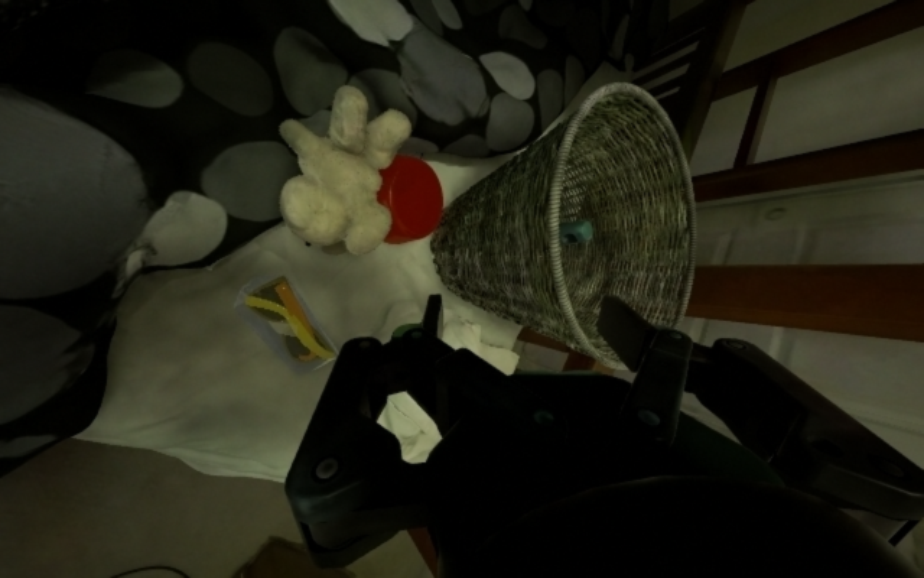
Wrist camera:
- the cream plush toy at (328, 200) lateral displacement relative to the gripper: 17.0 centimeters to the left.
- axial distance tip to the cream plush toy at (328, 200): 17.1 centimeters.
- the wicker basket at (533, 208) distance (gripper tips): 10.9 centimeters.
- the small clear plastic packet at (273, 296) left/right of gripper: Left.
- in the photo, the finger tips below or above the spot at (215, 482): Above.
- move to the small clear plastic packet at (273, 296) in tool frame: 22.2 centimeters to the left / 5.4 centimeters down / 12.1 centimeters forward.
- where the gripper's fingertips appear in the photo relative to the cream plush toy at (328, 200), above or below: Below.
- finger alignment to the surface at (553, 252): 3.9 centimeters to the right / 1.0 centimeters up.
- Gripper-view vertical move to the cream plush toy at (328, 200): Up.
